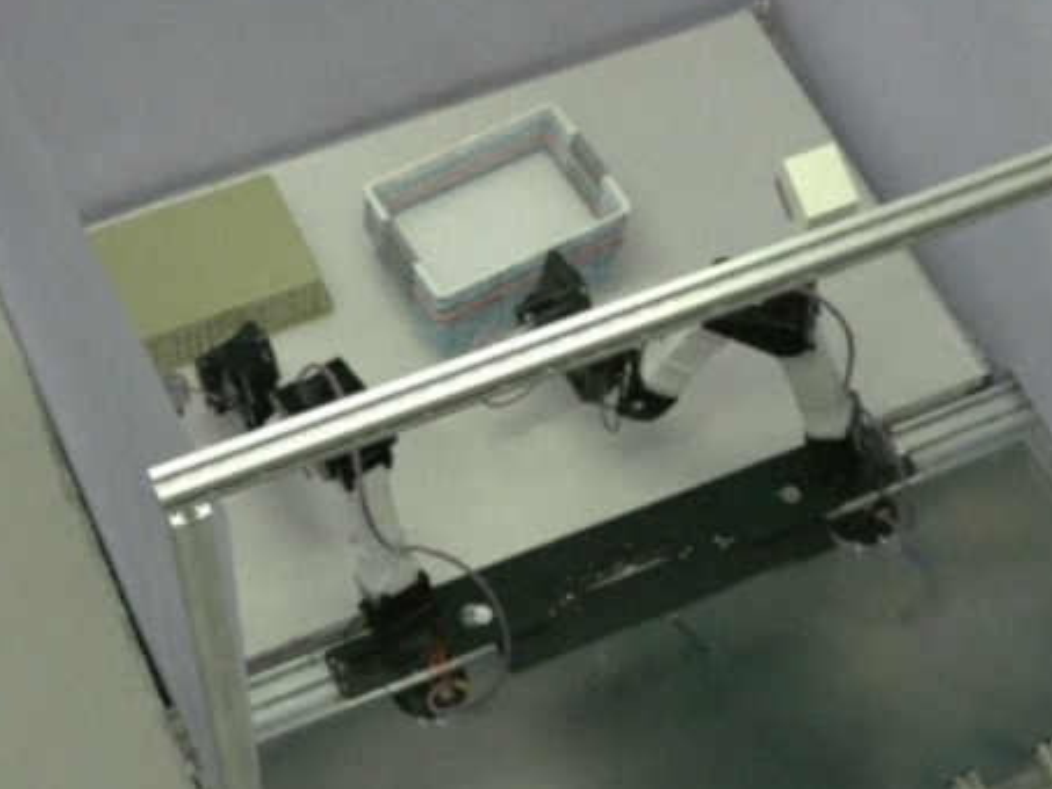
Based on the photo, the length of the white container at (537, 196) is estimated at 0.30m.
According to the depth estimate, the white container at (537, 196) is 3.01m from the camera.
